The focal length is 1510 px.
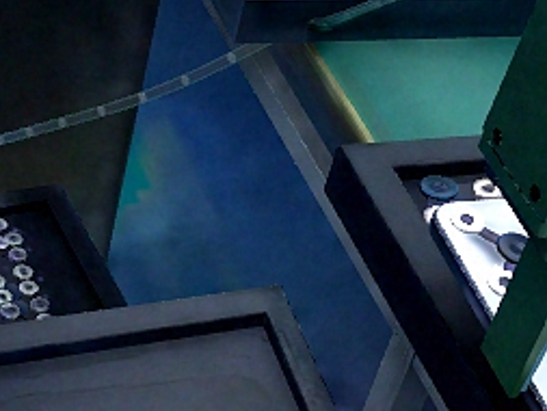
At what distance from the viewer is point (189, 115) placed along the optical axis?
1991 mm

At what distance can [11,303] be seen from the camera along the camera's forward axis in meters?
1.078

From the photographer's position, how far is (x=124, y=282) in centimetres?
173.0

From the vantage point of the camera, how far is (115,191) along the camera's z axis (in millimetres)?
1660

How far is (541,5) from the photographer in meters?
0.434

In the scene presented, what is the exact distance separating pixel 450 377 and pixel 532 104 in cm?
18.0

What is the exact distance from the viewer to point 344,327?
1753 mm

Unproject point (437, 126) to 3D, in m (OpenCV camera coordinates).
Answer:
(0.081, -0.039, 0.744)

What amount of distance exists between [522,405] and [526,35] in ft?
0.590

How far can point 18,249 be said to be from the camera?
111.9 cm

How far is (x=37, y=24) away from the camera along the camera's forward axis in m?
1.470

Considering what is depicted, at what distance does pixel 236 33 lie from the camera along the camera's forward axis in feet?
2.470

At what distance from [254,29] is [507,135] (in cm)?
31.7

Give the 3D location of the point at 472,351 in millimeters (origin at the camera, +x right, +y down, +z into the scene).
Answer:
(78, 57, 586)

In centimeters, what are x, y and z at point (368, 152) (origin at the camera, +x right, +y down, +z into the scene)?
(4.2, -2.3, 66.8)

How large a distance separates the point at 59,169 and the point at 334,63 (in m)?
0.883

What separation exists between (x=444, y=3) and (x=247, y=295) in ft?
0.634
